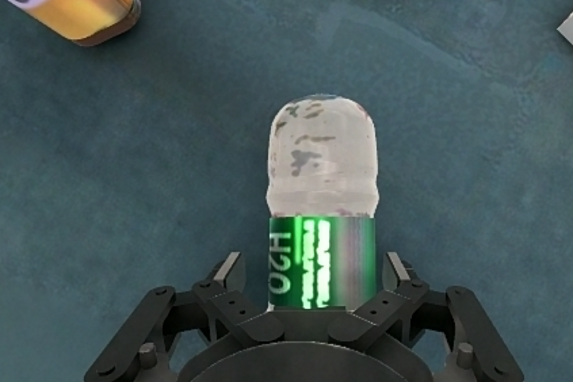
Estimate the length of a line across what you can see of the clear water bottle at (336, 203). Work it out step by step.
Physical span ≈ 6.1 cm
Endpoints: (268, 203), (377, 203)
Span in the image = 377 - 268 = 109 px
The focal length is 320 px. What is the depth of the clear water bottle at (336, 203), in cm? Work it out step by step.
Distance = focal length · physical span / span in the image = 320 · 6.1 / 109 = 17.9 cm
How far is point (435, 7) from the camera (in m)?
0.24
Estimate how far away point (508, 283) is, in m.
0.23
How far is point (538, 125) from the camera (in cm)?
23.2
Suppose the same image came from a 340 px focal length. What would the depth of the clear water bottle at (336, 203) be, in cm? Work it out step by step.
Distance = focal length · physical span / span in the image = 340 · 6.1 / 109 = 19.0 cm
